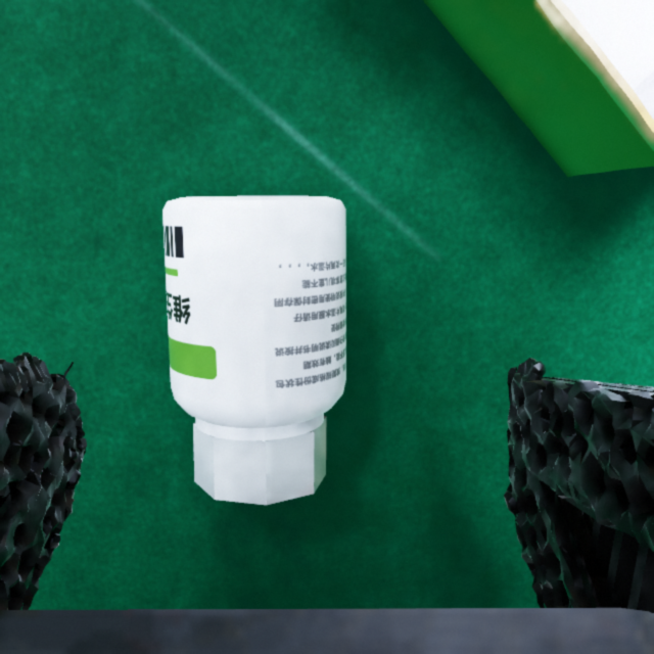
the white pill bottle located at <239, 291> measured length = 5.4 centimetres
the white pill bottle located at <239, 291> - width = 3.2 centimetres
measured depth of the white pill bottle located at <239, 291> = 11.3 centimetres
